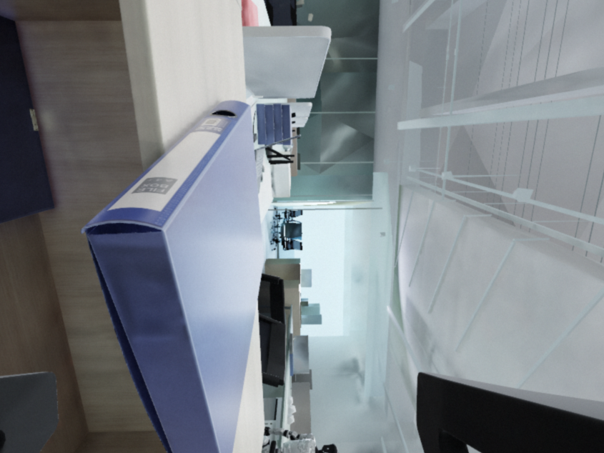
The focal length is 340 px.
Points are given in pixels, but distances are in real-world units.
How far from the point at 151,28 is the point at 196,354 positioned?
0.710 feet

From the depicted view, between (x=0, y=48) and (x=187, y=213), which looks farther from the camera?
(x=0, y=48)

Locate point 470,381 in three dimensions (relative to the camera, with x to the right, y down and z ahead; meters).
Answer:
(0.032, 0.029, 0.063)

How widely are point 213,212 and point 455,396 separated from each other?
0.210 meters

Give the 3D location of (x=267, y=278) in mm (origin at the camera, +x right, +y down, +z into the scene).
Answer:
(-156, 239, 1572)

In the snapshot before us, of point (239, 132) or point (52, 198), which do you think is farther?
point (52, 198)

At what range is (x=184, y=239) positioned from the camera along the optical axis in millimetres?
186

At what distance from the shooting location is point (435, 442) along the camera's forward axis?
0.231 ft

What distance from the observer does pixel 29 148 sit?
0.609m

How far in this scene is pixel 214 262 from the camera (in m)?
0.245

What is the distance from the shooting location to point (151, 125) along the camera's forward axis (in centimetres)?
25.2

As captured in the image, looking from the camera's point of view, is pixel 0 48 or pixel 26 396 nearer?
pixel 26 396

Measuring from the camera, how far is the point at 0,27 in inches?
22.02

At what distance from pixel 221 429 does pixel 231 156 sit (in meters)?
0.223

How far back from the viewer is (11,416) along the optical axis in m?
0.073

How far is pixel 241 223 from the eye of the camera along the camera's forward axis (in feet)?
1.164
